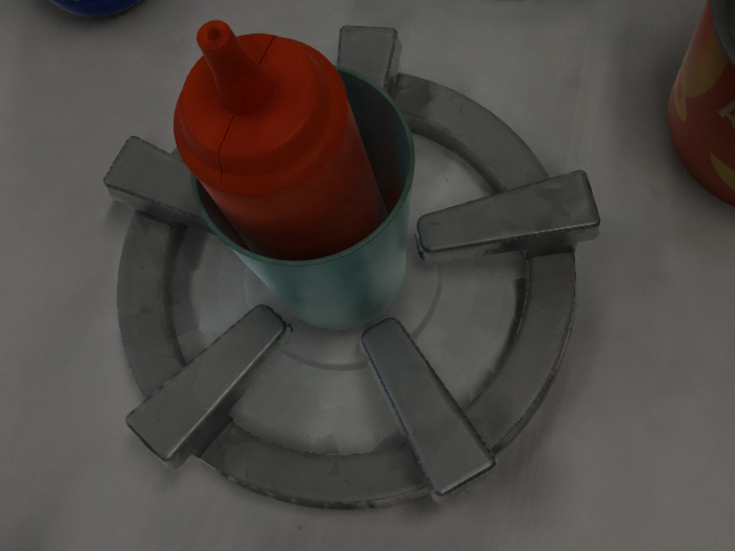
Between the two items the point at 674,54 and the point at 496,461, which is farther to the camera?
the point at 674,54

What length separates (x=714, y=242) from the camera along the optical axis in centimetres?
27.5

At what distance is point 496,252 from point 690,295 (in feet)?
0.192

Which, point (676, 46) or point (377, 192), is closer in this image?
point (377, 192)

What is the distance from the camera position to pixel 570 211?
254 mm

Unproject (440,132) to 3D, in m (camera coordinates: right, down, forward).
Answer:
(0.022, -0.043, 0.285)

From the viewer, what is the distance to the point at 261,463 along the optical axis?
253 millimetres

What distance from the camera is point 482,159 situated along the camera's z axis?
0.278 metres

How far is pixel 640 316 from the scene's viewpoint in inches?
10.61

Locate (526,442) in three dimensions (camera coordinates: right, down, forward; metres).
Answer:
(0.043, 0.046, 0.261)

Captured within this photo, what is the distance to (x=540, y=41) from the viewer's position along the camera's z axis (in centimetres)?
30.2

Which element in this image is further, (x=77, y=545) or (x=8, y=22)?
(x=8, y=22)

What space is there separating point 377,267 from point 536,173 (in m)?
0.076

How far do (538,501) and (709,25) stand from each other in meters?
0.130

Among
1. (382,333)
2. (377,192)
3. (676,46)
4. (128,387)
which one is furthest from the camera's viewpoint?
(676,46)

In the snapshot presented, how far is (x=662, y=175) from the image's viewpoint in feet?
0.929

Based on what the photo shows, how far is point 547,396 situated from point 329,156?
115mm

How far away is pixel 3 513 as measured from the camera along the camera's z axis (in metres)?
0.268

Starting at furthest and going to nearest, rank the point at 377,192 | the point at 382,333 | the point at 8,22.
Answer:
the point at 8,22, the point at 382,333, the point at 377,192

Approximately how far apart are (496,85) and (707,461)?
5.03 inches

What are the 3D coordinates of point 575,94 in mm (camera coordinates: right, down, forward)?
(64, -56, 295)

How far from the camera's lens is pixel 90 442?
0.893ft
